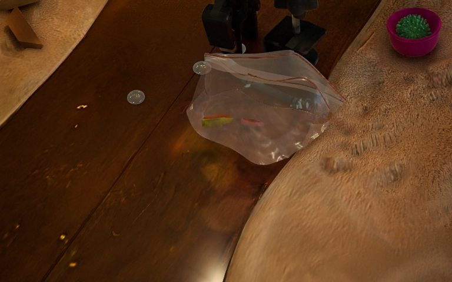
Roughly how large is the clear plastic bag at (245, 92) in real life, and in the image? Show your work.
Physical span ~ 14.6 cm
Edges: (202, 70), (323, 132)
Span in the image = sqrt((323 - 202)**2 + (132 - 70)**2) = 136 px
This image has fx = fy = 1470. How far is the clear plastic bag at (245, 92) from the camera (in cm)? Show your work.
Depth = focal length * physical span / span in the image = 1470 * 14.6 / 136 = 157.8 cm
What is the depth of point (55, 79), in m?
1.641
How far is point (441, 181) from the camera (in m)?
1.473
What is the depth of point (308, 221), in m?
1.446
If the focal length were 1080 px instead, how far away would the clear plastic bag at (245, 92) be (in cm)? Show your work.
Depth = focal length * physical span / span in the image = 1080 * 14.6 / 136 = 115.9 cm
